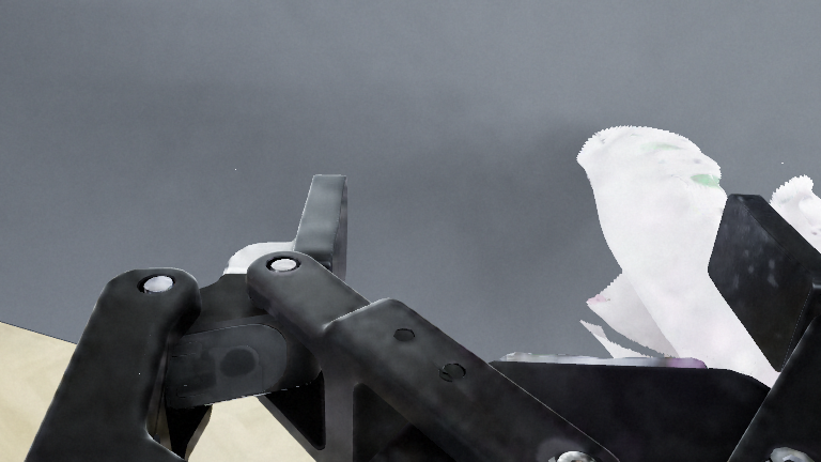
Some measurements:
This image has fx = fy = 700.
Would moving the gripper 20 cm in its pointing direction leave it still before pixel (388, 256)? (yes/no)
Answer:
yes
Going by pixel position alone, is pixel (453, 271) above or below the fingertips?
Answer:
below
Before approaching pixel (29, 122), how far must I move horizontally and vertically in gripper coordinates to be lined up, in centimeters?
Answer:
left: 27.4 cm / down: 8.2 cm
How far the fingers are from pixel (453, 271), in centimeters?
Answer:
34.7 cm
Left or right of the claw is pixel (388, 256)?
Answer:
left
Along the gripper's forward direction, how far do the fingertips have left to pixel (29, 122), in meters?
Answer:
0.285 m
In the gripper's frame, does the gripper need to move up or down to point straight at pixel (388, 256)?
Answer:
down
